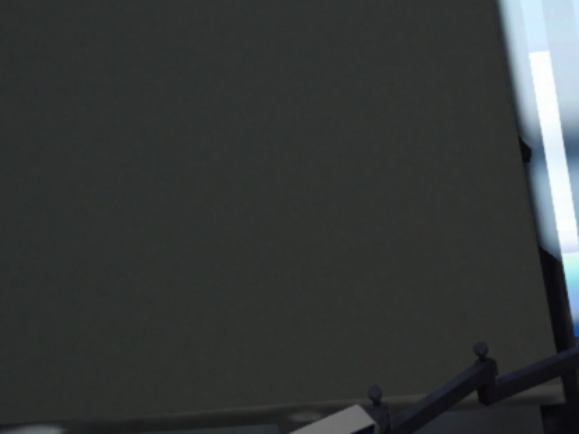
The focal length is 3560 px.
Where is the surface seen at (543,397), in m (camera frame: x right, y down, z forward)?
(0.352, 0.250, 4.945)

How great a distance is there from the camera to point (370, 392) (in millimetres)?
3905

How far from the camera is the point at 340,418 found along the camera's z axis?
3.609 metres

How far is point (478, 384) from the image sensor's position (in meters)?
4.045

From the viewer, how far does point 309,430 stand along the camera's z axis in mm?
3594

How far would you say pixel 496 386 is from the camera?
407.0 cm

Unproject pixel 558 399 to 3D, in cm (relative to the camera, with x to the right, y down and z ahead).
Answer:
(37.3, 25.4, 493.9)

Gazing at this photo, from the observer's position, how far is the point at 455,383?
402.1cm

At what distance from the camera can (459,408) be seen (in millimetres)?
4988

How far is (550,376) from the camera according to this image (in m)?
4.108

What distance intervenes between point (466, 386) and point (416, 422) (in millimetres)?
99

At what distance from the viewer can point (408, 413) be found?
395.8cm

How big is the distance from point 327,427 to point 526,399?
4.552 feet

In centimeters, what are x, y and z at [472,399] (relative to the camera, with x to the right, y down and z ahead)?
(25.6, 25.6, 497.8)
